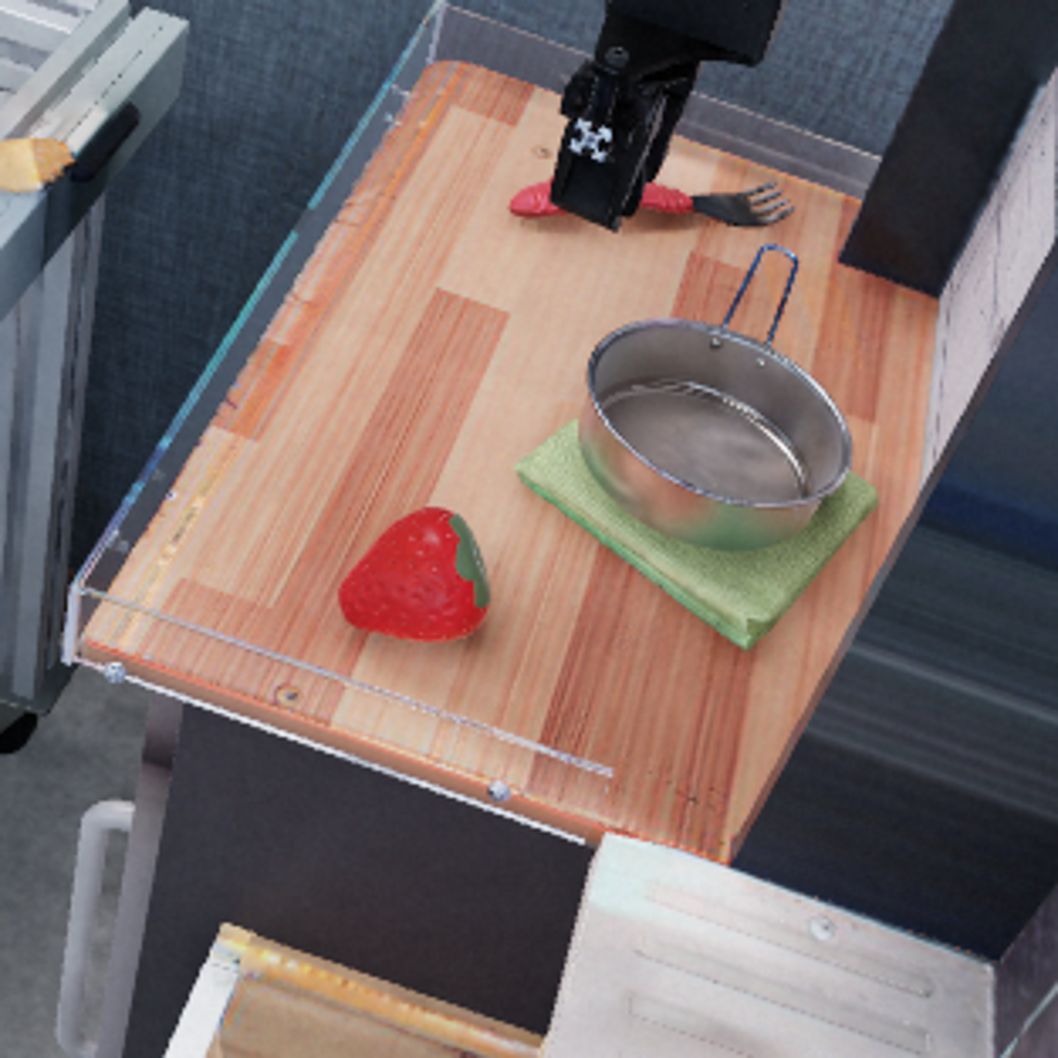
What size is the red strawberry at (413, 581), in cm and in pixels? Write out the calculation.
True size ~ 4.6 cm
Opposite edges: (341, 606), (482, 559)
Size in the image = sqrt((482 - 341)**2 + (606 - 559)**2) = 149 px
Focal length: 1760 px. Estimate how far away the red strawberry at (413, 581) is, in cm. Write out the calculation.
Depth = focal length * true size / size in the image = 1760 * 4.6 / 149 = 54.3 cm
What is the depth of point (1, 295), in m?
0.67
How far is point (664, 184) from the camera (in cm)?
77.6
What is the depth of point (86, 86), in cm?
74.4
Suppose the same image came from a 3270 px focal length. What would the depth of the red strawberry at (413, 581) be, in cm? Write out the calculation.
Depth = focal length * true size / size in the image = 3270 * 4.6 / 149 = 101.0 cm
